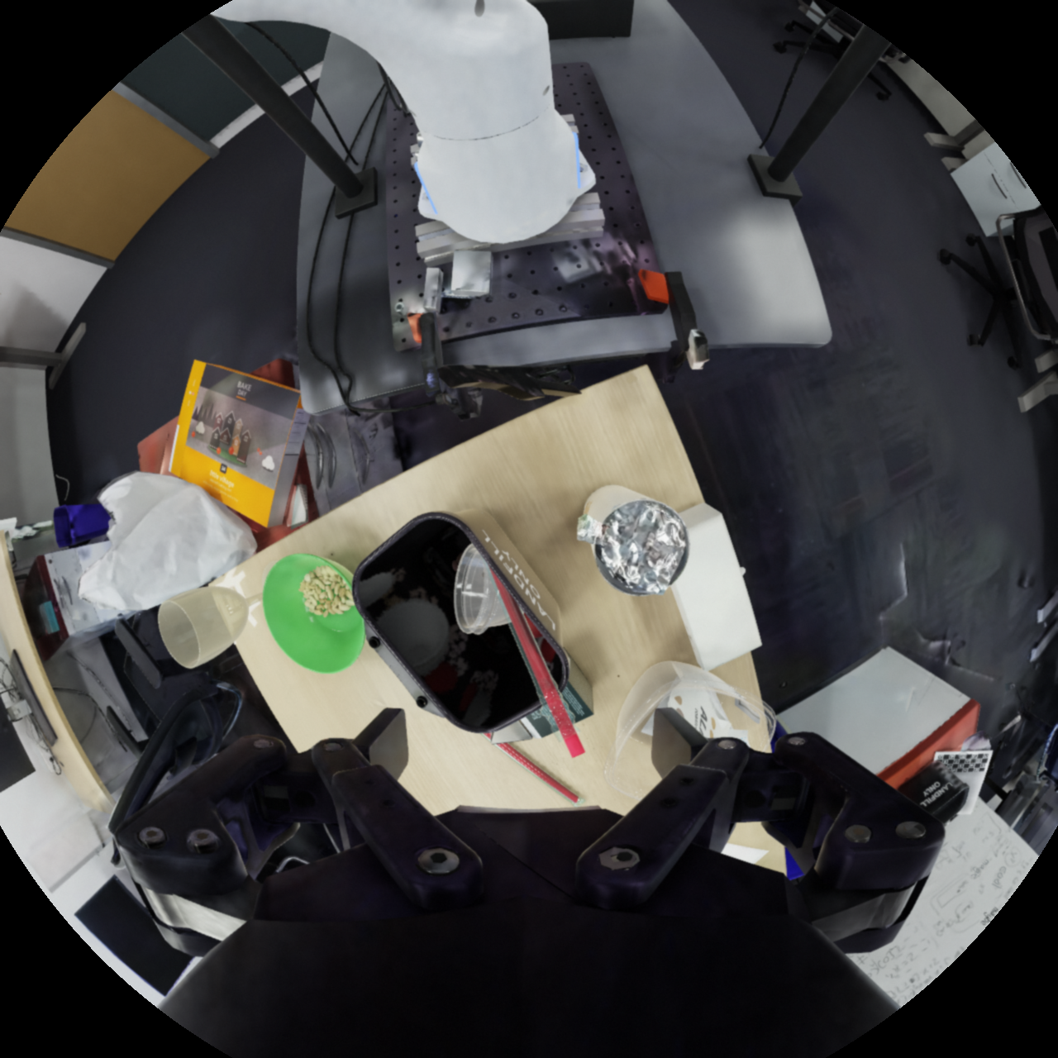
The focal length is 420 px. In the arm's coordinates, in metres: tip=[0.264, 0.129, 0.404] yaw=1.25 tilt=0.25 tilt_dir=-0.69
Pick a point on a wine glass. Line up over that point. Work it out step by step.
Wine glass: at (209, 628)
Spot straight below the gripper: (556, 548)
Gap right in the image ~ -0.351 m
Gap up in the image ~ -0.061 m
Image right, in the arm's axes = (cos(yaw), sin(yaw)) = (cos(1.25), sin(1.25)) = (0.315, 0.949)
Image up, in the arm's axes = (-sin(yaw), cos(yaw)) = (-0.949, 0.315)
Move = gap right * image right + gap up * image up = -0.351 * (0.315, 0.949) + (-0.061) * (-0.949, 0.315) = (-0.053, -0.352) m
Goal = tip + move = (0.264, 0.129) + (-0.053, -0.352) = (0.211, -0.223) m
Distance to move = sqrt((-0.053)**2 + (-0.352)**2) = 0.356 m
Lined up before moving (within 0.02 m)? 0.356 >= 0.02, so no
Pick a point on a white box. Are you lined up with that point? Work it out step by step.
White box: at (700, 598)
Spot straight below the gripper: (556, 548)
Gap right in the image ~ 0.158 m
Gap up in the image ~ -0.041 m
Image right, in the arm's axes = (cos(yaw), sin(yaw)) = (cos(1.25), sin(1.25)) = (0.315, 0.949)
Image up, in the arm's axes = (-sin(yaw), cos(yaw)) = (-0.949, 0.315)
Move = gap right * image right + gap up * image up = 0.158 * (0.315, 0.949) + (-0.041) * (-0.949, 0.315) = (0.089, 0.137) m
Goal = tip + move = (0.264, 0.129) + (0.089, 0.137) = (0.353, 0.266) m
Distance to move = sqrt(0.089**2 + 0.137**2) = 0.163 m
Lined up (within 0.02 m)? 0.163 >= 0.02, so no
